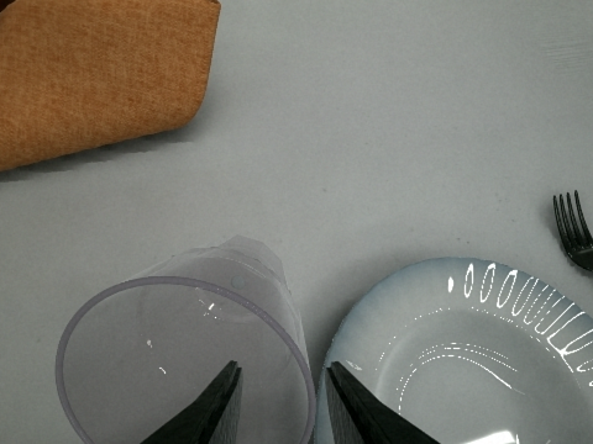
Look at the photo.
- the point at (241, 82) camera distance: 25.8 cm
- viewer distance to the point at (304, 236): 21.5 cm
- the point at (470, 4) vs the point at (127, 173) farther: the point at (470, 4)
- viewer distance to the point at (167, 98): 19.4 cm
